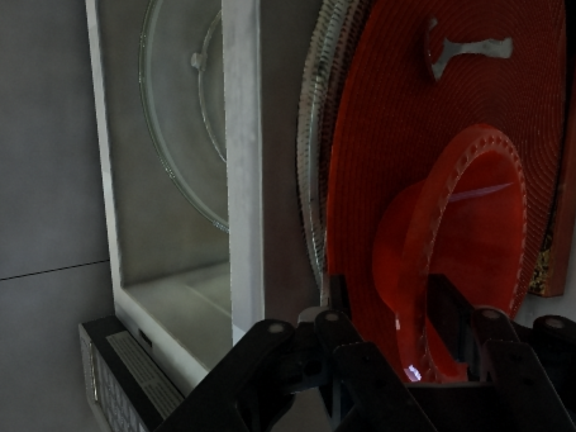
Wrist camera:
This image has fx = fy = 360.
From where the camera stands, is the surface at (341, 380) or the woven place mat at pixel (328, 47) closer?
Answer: The surface at (341, 380), I think.
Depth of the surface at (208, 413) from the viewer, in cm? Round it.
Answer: Approximately 9 cm.
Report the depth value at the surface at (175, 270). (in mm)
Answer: Estimated at 414 mm.
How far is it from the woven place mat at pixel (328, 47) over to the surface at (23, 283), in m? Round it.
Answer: The distance is about 0.37 m.
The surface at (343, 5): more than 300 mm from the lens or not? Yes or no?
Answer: No.
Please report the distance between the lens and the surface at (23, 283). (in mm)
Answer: Somewhere near 380 mm.
